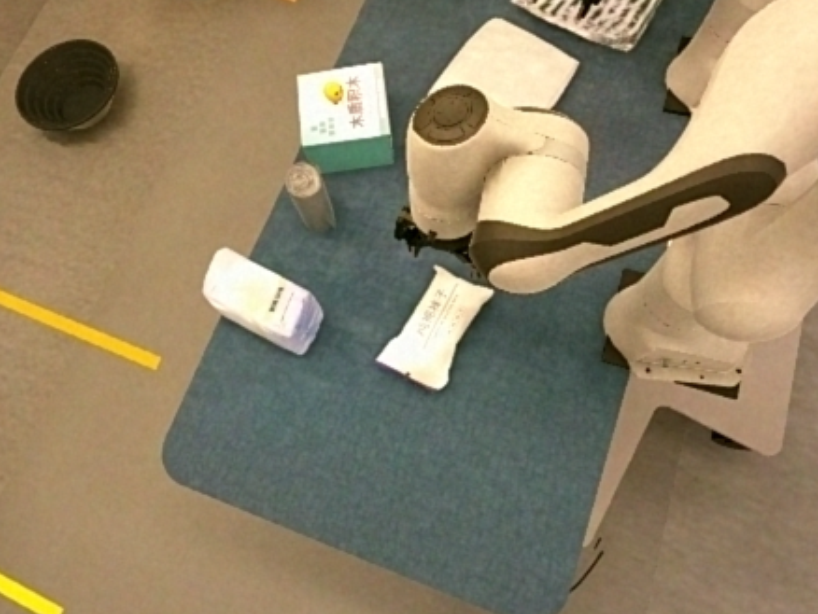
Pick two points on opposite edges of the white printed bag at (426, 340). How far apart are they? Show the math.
True size ~ 20.0 cm
Edges: (406, 380), (459, 278)
Size in pixels = sqrt((459 - 406)**2 + (380 - 278)**2) = 115 px
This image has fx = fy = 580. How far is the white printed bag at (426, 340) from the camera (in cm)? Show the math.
Distance from the camera = focal length * true size / size in pixels = 580 * 20.0 / 115 = 100.9 cm
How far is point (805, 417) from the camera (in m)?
1.553
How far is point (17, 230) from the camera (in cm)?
213.1
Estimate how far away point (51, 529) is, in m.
1.760
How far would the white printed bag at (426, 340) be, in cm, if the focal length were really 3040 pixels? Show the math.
Distance from the camera = focal length * true size / size in pixels = 3040 * 20.0 / 115 = 528.7 cm
